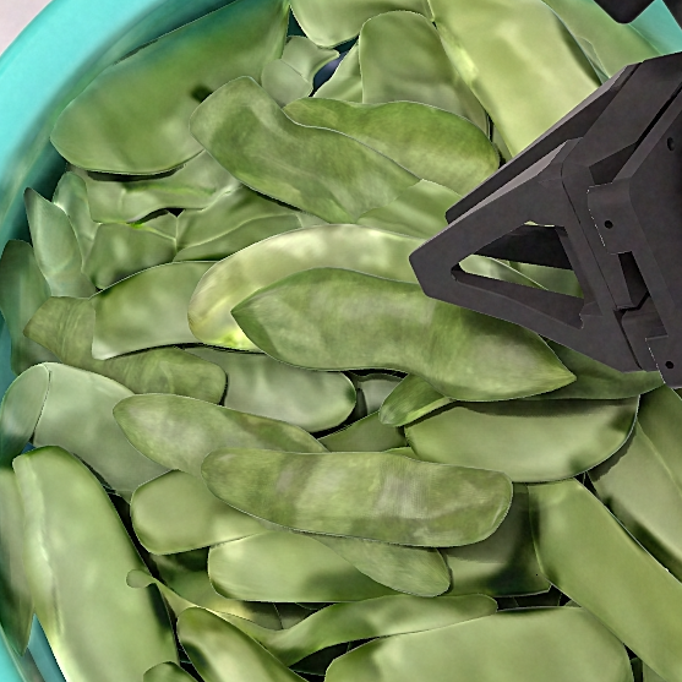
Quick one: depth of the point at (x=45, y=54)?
Looks like 903mm.
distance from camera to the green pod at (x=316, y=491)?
Close to 878mm.
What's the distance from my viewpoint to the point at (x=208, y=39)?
Roughly 937mm from the viewpoint.
